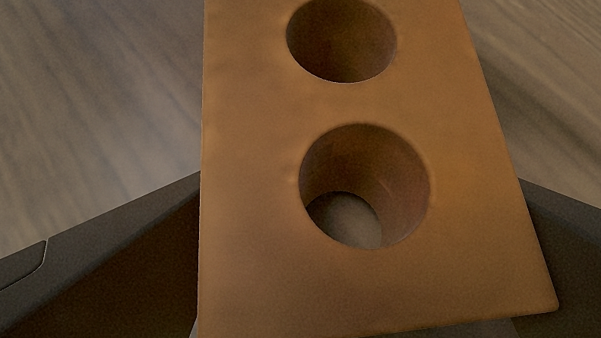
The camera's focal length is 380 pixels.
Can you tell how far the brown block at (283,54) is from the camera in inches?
2.6 inches
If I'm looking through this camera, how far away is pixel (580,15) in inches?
4.9 inches
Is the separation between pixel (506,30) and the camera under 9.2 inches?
yes
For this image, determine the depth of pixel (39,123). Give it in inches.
4.3 inches
